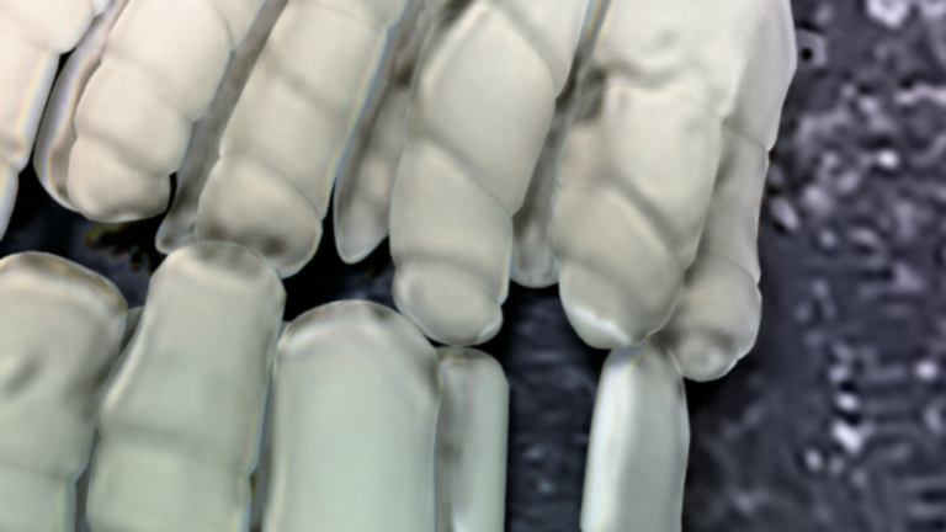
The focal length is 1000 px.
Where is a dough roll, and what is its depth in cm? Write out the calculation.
Position in the image: (347, 367)
Endpoints: (268, 413), (437, 423)
Apparent size = sqrt((437 - 268)^2 + (423 - 413)^2) = 169 px
Physical size ≈ 2.4 cm
Distance = focal length * physical size / apparent size = 1000 * 2.4 / 169 = 14.2 cm
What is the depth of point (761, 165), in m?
0.179
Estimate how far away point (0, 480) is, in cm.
13.4
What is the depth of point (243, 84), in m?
0.176
